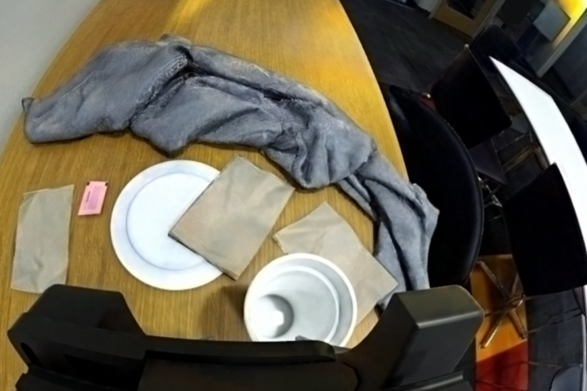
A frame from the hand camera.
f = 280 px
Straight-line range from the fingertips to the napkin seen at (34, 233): 37 cm.
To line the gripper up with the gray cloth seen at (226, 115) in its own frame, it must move 10 cm up.
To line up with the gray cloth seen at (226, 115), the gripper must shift left.
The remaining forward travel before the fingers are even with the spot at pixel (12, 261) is 14 cm.
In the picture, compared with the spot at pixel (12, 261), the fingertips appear lower.
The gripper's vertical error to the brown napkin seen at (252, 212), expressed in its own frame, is 3 cm down.
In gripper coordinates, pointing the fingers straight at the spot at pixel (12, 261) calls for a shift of 35 cm left and 6 cm down.
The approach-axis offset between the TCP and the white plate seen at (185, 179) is 26 cm.
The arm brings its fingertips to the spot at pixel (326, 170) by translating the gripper 11 cm right, 2 cm up and 29 cm forward.
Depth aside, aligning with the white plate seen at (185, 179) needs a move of 10 cm left and 1 cm up.
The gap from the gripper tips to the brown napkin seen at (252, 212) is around 24 cm.
